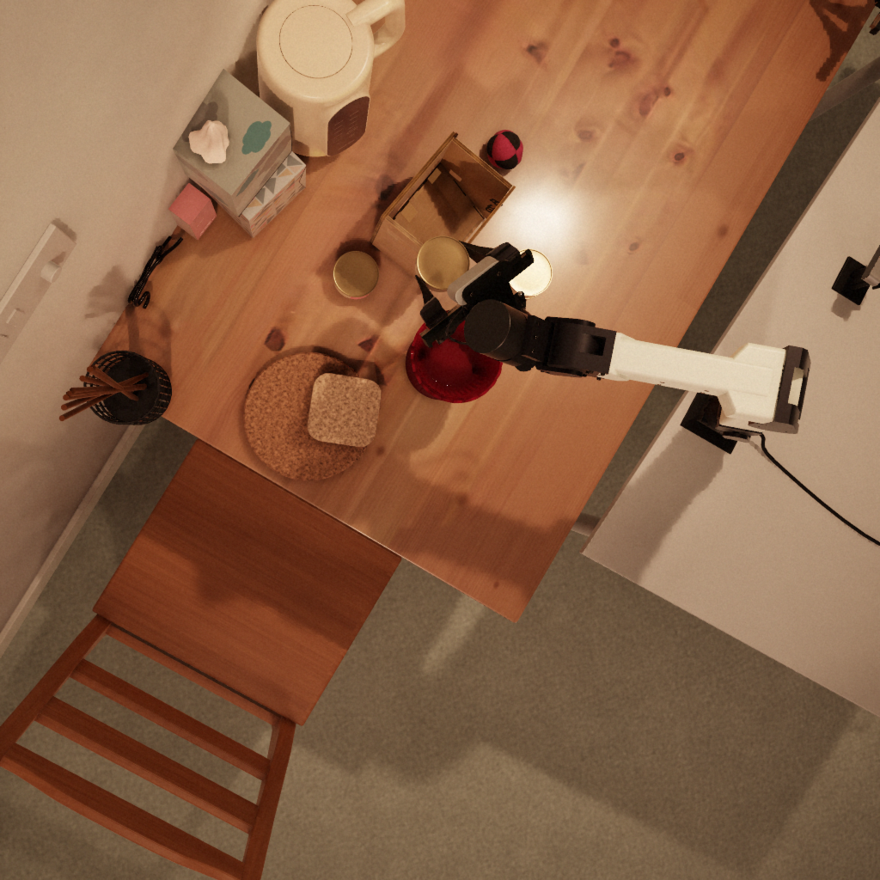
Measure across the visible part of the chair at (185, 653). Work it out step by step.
Real size: about 42.8 cm
Edges: (96, 601), (304, 723)
Apparent size = sqrt((304 - 96)^2 + (723 - 601)^2) = 241 px
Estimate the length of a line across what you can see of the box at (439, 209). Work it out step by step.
Real size: about 11.5 cm
Edges: (408, 183), (474, 239)
Apparent size = sqrt((474 - 408)^2 + (239 - 183)^2) = 87 px
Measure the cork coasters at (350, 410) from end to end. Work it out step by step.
Real size: about 9.9 cm
Edges: (310, 404), (378, 415)
Apparent size = sqrt((378 - 310)^2 + (415 - 404)^2) = 69 px
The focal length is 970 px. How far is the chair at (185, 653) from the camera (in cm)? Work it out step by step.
Distance = focal length * real size / apparent size = 970 * 42.8 / 241 = 172.3 cm
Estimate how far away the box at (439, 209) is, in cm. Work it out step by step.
Distance = focal length * real size / apparent size = 970 * 11.5 / 87 = 128.2 cm
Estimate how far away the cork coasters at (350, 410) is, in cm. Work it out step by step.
Distance = focal length * real size / apparent size = 970 * 9.9 / 69 = 139.2 cm
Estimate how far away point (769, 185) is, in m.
1.55
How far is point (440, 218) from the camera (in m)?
1.44
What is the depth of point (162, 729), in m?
2.14
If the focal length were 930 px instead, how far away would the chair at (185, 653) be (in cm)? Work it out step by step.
Distance = focal length * real size / apparent size = 930 * 42.8 / 241 = 165.2 cm
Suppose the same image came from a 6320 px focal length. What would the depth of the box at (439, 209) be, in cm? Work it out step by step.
Distance = focal length * real size / apparent size = 6320 * 11.5 / 87 = 835.4 cm
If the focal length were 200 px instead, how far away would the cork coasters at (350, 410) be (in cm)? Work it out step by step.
Distance = focal length * real size / apparent size = 200 * 9.9 / 69 = 28.7 cm
